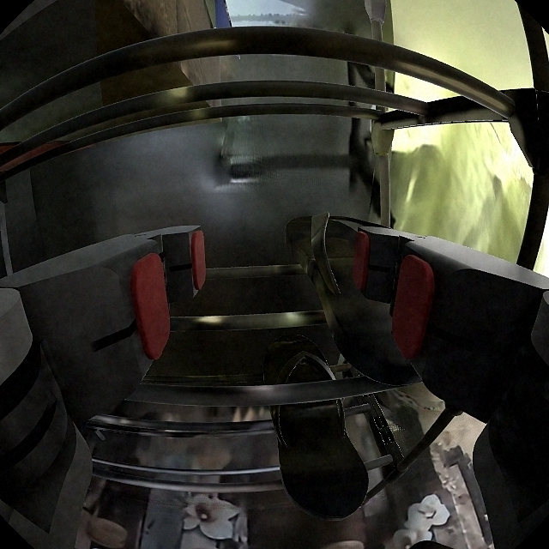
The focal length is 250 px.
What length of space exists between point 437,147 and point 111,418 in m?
0.637

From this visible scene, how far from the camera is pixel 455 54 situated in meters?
0.252

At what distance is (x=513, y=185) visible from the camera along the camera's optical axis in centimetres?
33.5

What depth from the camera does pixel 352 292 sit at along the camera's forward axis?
0.619ft

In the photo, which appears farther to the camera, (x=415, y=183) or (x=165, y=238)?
(x=415, y=183)

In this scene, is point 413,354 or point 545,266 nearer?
point 413,354

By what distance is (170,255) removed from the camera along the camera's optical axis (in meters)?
0.125

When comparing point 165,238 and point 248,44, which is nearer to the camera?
point 248,44

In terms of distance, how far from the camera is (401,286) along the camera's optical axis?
0.086 m

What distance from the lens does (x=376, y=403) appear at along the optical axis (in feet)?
0.964

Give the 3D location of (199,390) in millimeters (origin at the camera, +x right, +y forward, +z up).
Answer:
(-42, 126, -65)

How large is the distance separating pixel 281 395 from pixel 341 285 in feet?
0.346

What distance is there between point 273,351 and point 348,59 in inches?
14.21

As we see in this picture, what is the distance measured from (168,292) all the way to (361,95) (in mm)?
173

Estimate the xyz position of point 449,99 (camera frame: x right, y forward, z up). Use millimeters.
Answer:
(116, 109, 116)

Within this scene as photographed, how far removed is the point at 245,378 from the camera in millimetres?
342

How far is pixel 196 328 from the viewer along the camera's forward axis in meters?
0.187
